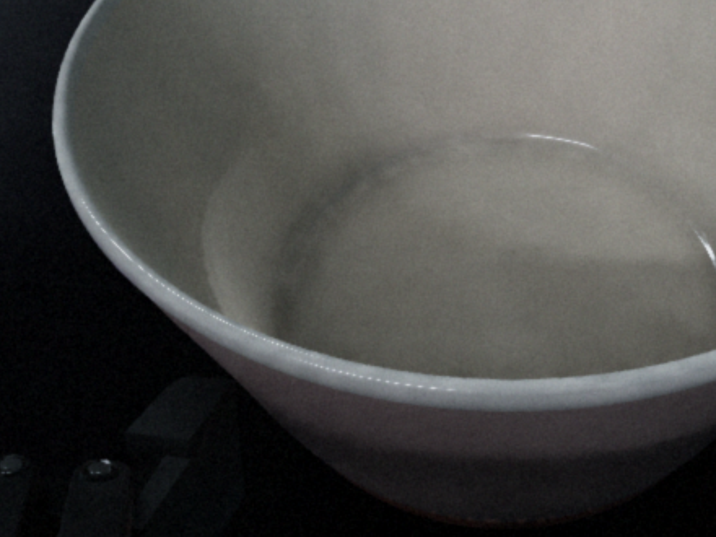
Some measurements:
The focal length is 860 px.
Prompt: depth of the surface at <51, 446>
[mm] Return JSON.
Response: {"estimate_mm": 170}

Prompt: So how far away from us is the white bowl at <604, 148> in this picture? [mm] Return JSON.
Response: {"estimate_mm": 184}

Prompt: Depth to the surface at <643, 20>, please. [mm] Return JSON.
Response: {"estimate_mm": 165}

